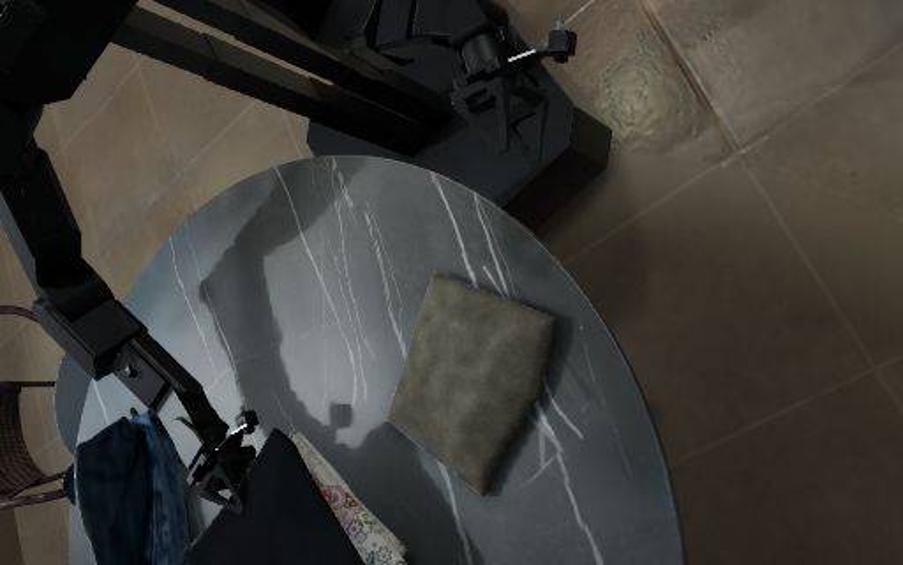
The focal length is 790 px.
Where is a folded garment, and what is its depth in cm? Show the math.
Position in the image: (466, 408)
Endpoints: (438, 460), (500, 296)
Span in the image = sqrt((500 - 438)^2 + (460 - 296)^2) = 175 px
Real span ≈ 24.9 cm
Depth = focal length * real span / span in the image = 790 * 24.9 / 175 = 112.4 cm
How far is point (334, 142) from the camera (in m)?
2.03
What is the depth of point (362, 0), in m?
1.12
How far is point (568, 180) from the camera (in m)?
1.78
